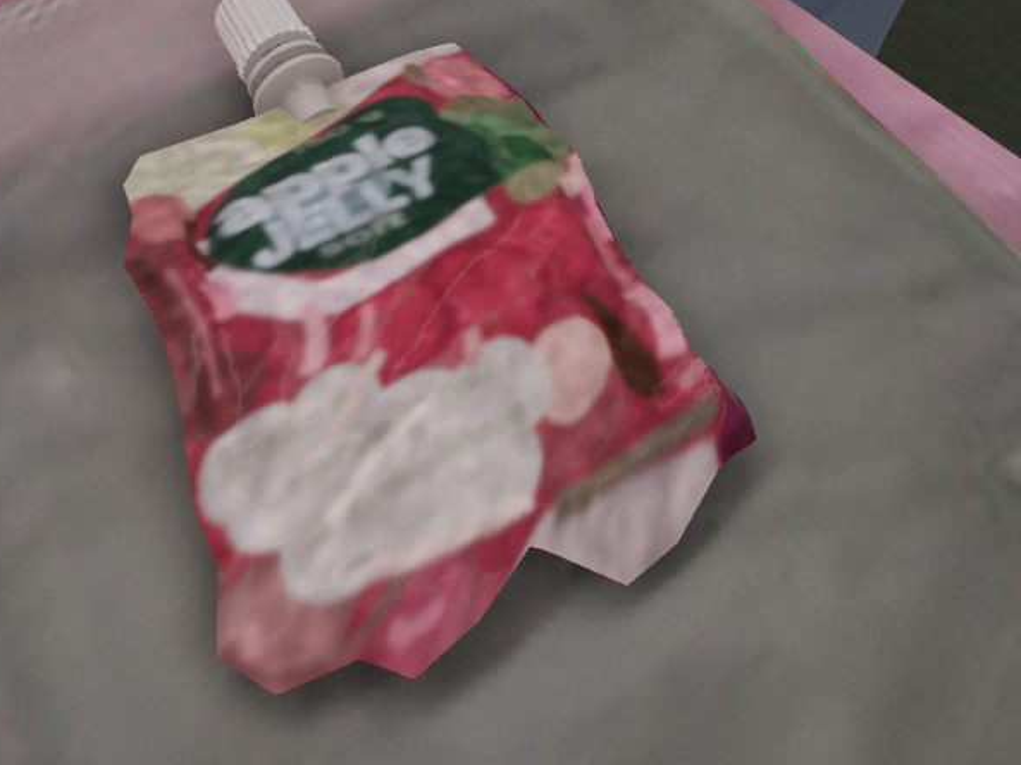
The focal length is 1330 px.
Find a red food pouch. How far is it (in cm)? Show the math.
Location: (467, 262)
Edge pixels: (184, 433), (618, 241)
Size in the image = √((618 − 184)² + (433 − 241)²) = 475 px
True size ≈ 8.5 cm
Distance = focal length × true size / size in the image = 1330 × 8.5 / 475 = 23.8 cm
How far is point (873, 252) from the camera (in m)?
0.266
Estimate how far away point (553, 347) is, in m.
0.225
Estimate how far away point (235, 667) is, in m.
0.216
